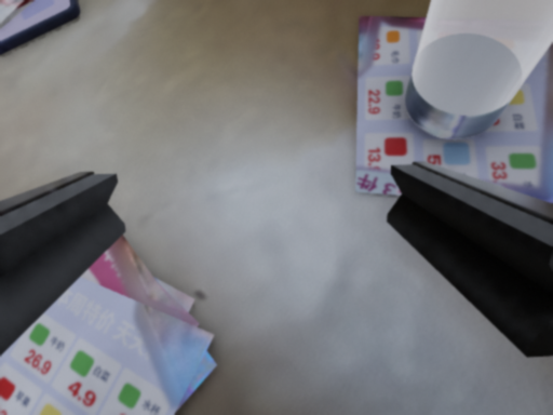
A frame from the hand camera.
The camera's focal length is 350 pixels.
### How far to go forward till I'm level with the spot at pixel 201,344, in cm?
3.9 centimeters

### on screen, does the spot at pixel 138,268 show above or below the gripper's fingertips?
below

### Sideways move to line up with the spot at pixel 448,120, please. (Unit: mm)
right: 111 millimeters

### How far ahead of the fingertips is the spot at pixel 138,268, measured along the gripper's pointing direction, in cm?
7.6 centimeters

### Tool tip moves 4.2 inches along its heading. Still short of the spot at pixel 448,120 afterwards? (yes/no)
no

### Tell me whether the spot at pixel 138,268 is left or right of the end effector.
left

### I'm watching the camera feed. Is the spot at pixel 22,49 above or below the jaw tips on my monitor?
above

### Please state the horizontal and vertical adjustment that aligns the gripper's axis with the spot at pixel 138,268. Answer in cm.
left: 7.8 centimeters and down: 7.3 centimeters

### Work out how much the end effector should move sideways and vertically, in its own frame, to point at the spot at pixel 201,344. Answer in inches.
left: 1.3 inches and down: 4.1 inches

